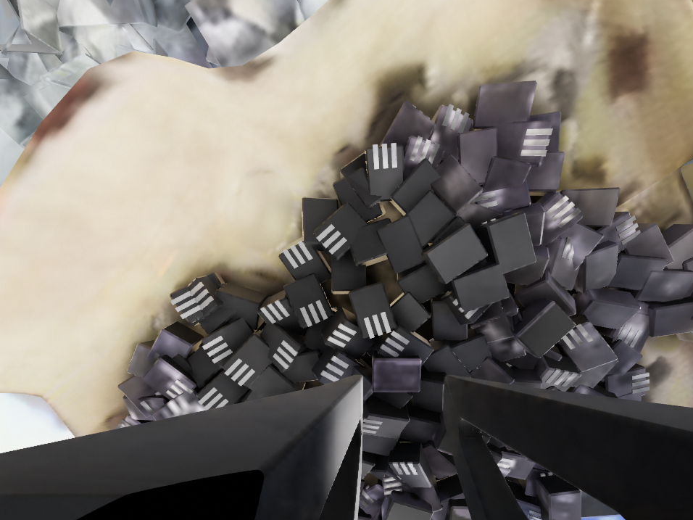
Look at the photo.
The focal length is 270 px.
How big a vertical shift, in the gripper frame, aims the gripper at the point at (130,166), in centimeters?
Up: 7 centimeters.
How far does the point at (596,364) sit from the gripper fingertips, in centimeters?
Around 7 centimeters.
How far forward of the tool tip is the point at (115,294), along the tool axis, in centimeters?
Around 2 centimeters.
Is the tool tip left of the point at (130,166)?
No.
For alignment with the point at (115,294), how should the TCP move sideways and vertically in the tool frame, in centimeters?
Left: 11 centimeters, up: 3 centimeters.
Distance of the point at (130,166) from the lens, in centimeters?
Around 8 centimeters.
